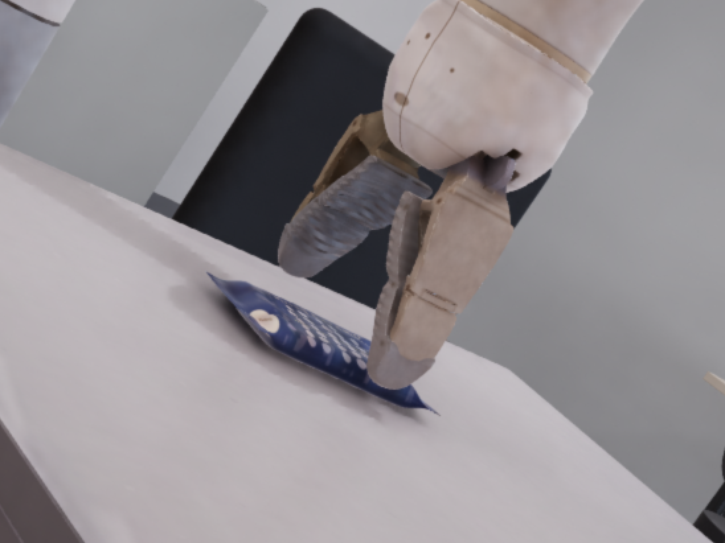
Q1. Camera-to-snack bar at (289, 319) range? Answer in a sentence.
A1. The snack bar at (289, 319) lies at roughly 26.5 in from the camera.

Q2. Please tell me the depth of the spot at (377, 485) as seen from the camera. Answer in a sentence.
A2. The camera sees the spot at (377, 485) at a depth of 22.2 in.

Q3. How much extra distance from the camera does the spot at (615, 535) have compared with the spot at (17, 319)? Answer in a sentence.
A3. The depth offset of the spot at (615, 535) relative to the spot at (17, 319) is 10.3 in.

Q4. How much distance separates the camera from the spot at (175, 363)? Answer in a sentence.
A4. Seen from the camera, the spot at (175, 363) lies at a depth of 21.5 in.

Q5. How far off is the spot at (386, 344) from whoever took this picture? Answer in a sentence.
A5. The spot at (386, 344) appears at a camera distance of 25.3 in.

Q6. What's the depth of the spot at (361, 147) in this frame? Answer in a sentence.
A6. The spot at (361, 147) has a depth from the camera of 28.5 in.

